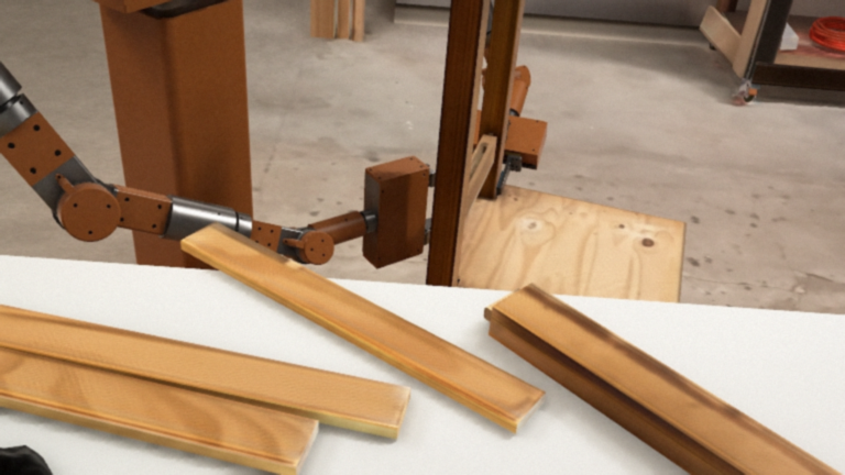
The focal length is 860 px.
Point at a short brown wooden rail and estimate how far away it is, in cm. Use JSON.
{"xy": [612, 367], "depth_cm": 58.1}
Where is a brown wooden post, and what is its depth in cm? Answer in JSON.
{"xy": [500, 43], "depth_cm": 140.4}
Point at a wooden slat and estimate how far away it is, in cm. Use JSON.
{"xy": [151, 416], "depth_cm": 53.9}
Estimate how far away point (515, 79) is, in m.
1.726
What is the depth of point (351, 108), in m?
2.877
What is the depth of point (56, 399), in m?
0.545
